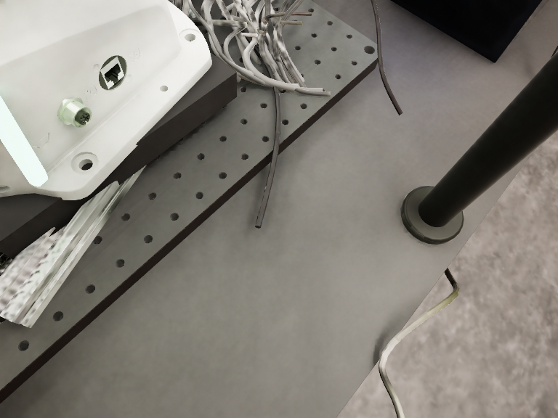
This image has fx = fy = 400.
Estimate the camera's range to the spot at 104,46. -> 23.6 cm
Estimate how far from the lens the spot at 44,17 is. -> 20.0 cm
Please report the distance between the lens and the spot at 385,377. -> 27.1 cm
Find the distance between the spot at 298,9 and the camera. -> 41.1 cm
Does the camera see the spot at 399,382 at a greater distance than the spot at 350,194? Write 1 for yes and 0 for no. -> 1
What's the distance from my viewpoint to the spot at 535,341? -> 116.8 cm
